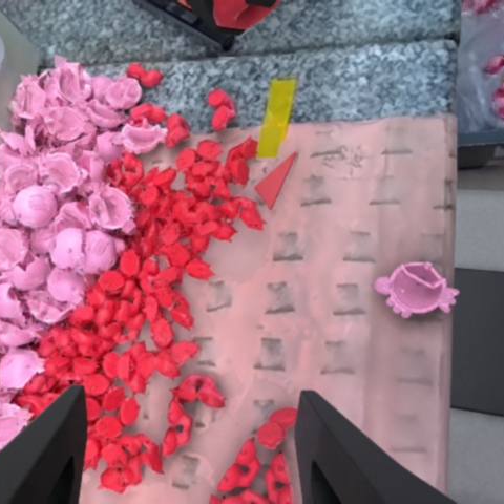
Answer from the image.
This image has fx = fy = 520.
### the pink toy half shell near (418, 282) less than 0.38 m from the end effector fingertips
Yes

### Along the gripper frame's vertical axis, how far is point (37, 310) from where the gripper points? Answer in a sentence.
For the arm to point straight at point (37, 310), its up/down shift in the gripper's frame is 0.10 m down.

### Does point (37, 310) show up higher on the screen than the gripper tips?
Yes.

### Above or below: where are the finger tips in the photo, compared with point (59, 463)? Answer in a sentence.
The finger tips appear above point (59, 463) in the photo.

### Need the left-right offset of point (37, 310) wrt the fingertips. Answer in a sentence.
The arm's lateral step to align the jaws with point (37, 310) is 0.10 m left.

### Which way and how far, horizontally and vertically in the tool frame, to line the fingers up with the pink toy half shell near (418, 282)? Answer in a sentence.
To line the gripper up with the pink toy half shell near (418, 282) in its own frame, it should move 0.13 m right and 0.06 m down.

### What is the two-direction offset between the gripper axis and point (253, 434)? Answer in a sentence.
Relative to where the gripper currently aims, point (253, 434) lies 0.04 m right and 0.15 m down.

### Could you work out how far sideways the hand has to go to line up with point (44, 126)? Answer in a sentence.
Lining my fingers up with point (44, 126) takes a sideways move of 0.11 m left.

